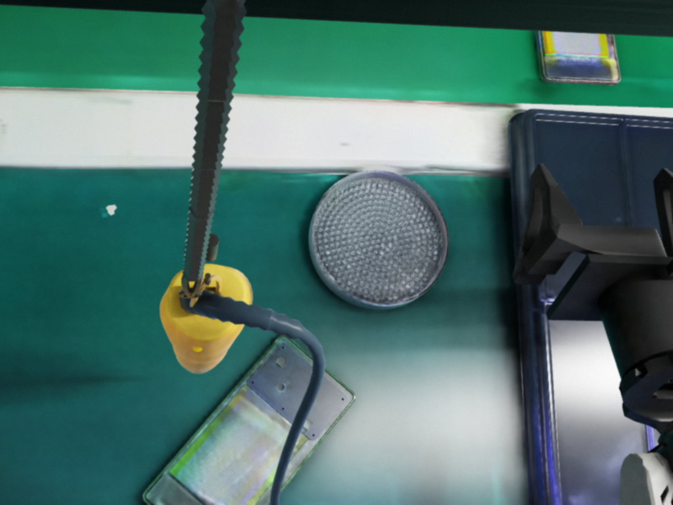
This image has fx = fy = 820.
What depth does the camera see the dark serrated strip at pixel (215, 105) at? around 17.2 cm
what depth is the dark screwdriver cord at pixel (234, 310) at around 34.4 cm
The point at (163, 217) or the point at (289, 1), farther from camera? the point at (163, 217)
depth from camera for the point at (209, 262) around 67.6 cm
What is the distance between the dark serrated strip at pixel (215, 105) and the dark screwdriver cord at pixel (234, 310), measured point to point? around 18.1 cm
